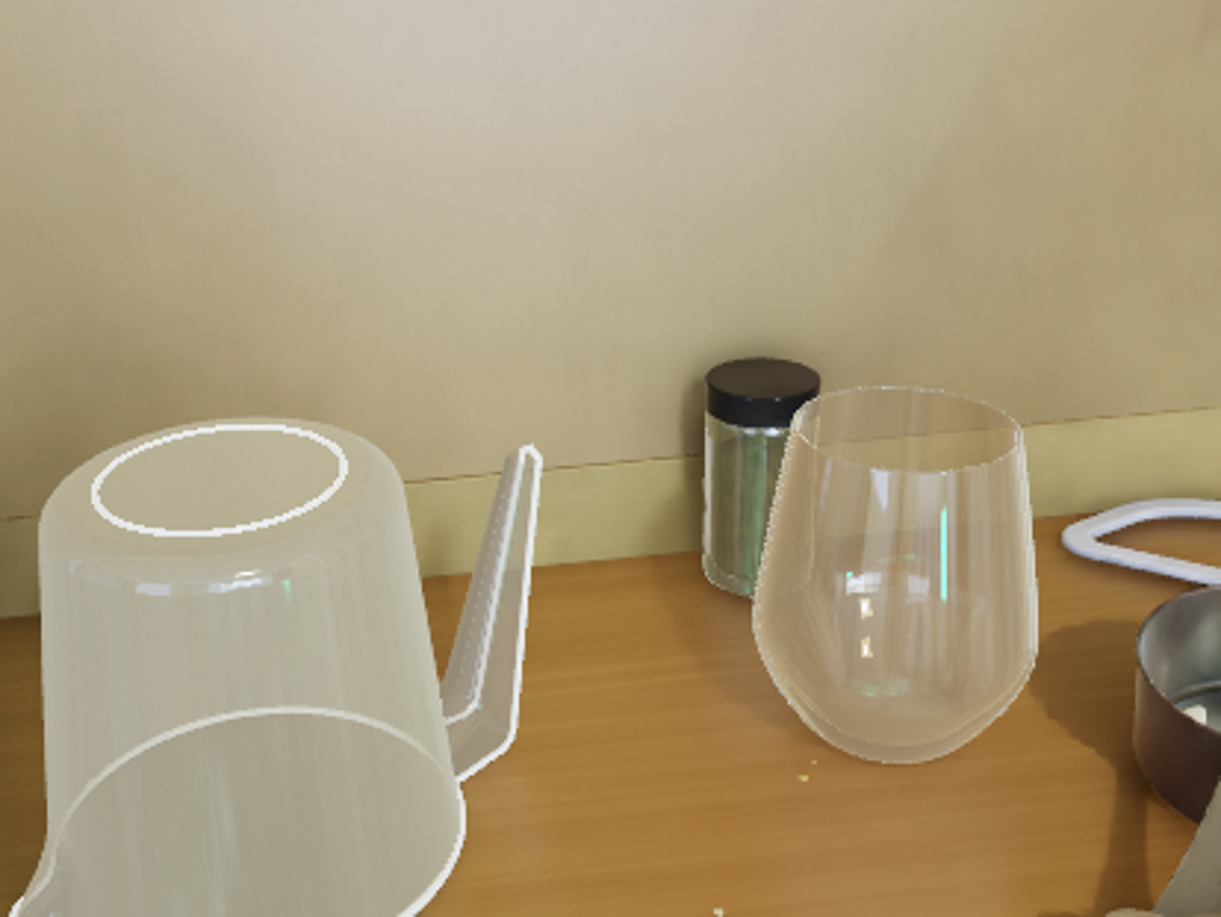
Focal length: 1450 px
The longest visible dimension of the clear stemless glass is 4.8 inches.
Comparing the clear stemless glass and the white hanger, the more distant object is the white hanger.
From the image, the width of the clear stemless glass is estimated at 3.3 inches.
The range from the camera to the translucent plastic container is 14.9 inches.
